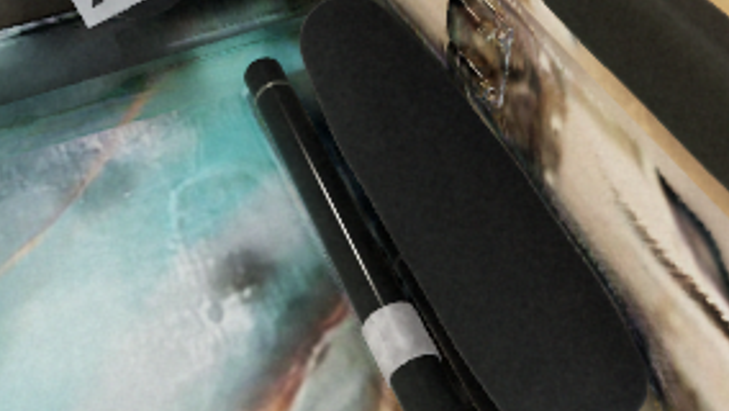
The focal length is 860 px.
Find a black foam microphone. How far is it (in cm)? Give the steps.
Location: (414, 150)
Endpoints: (406, 260), (527, 179)
Size in the image = √((527 - 406)² + (260 - 179)²) = 146 px
True size ≈ 5.3 cm
Distance from the camera = focal length · true size / size in the image = 860 · 5.3 / 146 = 31.2 cm
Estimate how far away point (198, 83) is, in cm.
45.6
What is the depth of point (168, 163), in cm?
41.3
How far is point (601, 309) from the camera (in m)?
0.270
